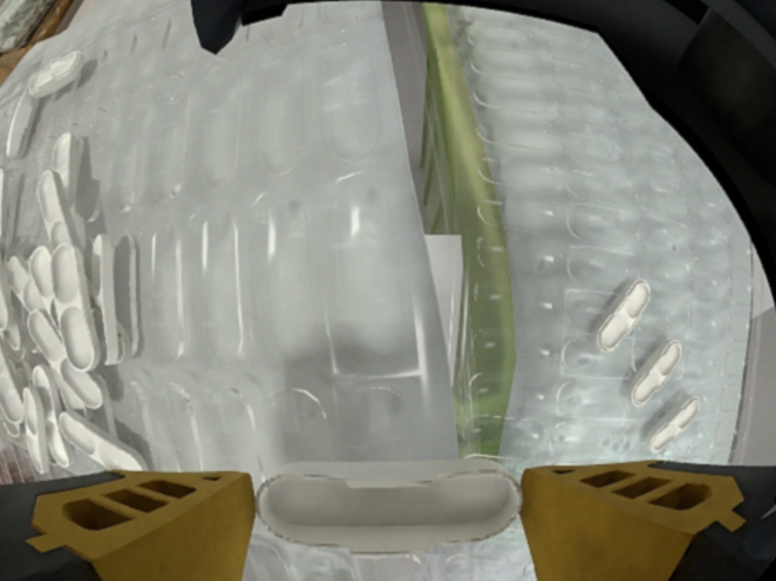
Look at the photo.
how much to nudge the hand left or right for the white insert at x=105, y=297
Roughly is fine.
left 5 inches
Up or down in my own frame, to aim at the white insert at x=105, y=297?
up
How far into the scene is the white insert at x=105, y=297, counting from the camera? Roughly is fine.
5 inches
